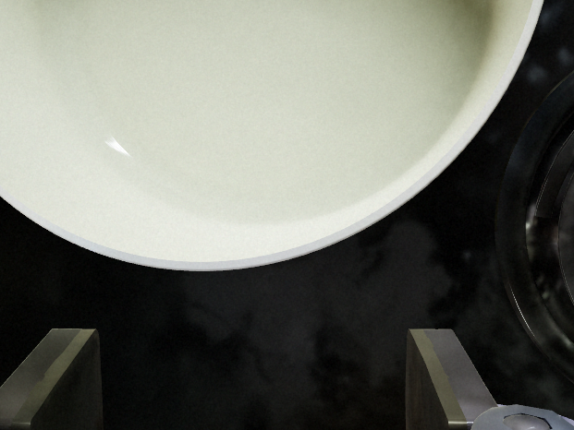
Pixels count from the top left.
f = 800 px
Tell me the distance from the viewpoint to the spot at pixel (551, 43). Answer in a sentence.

The spot at pixel (551, 43) sits 379 millimetres from the camera.

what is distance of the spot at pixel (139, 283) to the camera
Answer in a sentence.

The spot at pixel (139, 283) appears at a camera distance of 420 millimetres.

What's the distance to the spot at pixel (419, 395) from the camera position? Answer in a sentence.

The spot at pixel (419, 395) is at a depth of 123 millimetres.

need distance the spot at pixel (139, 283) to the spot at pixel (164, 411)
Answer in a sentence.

In the real scene, the spot at pixel (139, 283) and the spot at pixel (164, 411) are separated by 67 millimetres, point to point.

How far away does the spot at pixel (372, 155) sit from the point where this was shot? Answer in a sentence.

The camera is separated from the spot at pixel (372, 155) by 378 millimetres.

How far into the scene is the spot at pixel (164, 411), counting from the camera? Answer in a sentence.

In camera coordinates, the spot at pixel (164, 411) has a depth of 419 millimetres.

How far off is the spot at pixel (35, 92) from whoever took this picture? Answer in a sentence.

Relative to the camera, the spot at pixel (35, 92) sits at a depth of 375 millimetres.

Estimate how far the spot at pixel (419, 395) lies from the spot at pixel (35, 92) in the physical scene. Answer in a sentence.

Going straight from the spot at pixel (35, 92) to the spot at pixel (419, 395) covers 300 millimetres.

